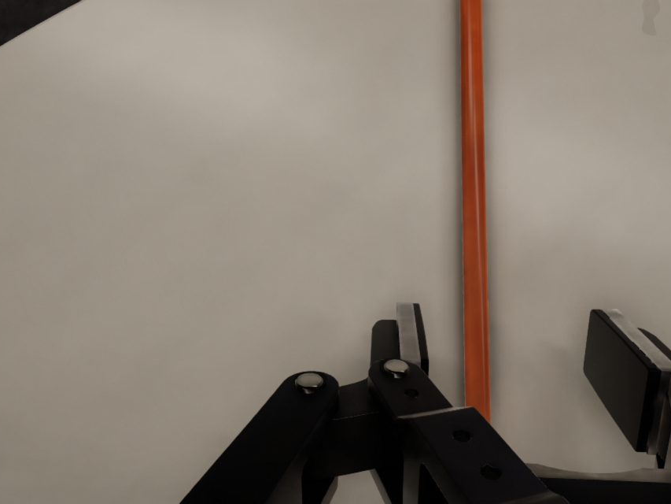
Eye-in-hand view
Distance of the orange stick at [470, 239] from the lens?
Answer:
0.175 m
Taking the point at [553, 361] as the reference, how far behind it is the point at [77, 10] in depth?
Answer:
0.036 m
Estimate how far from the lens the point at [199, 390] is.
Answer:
0.179 m
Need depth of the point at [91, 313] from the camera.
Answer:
0.187 m
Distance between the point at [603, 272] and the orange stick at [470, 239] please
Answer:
0.047 m
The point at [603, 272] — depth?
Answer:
0.178 m
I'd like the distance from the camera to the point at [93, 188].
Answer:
0.195 m
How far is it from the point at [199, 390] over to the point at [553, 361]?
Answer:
0.118 m
